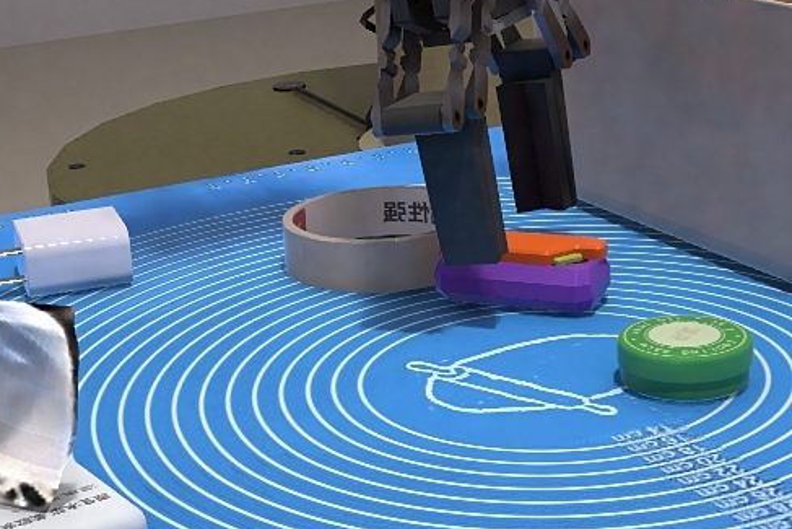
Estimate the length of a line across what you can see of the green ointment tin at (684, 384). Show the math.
Physical size ≈ 4.0 cm
Edge pixels: (626, 384), (746, 384)
Size in the image = 746 - 626 = 120 px
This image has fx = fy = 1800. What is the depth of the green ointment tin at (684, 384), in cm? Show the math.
Distance from the camera = focal length · physical size / size in the image = 1800 · 4.0 / 120 = 60.0 cm
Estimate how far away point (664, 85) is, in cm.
74.4
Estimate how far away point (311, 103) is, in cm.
145.0
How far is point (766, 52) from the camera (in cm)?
67.7
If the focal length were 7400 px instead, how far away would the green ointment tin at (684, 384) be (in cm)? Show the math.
Distance from the camera = focal length · physical size / size in the image = 7400 · 4.0 / 120 = 246.7 cm
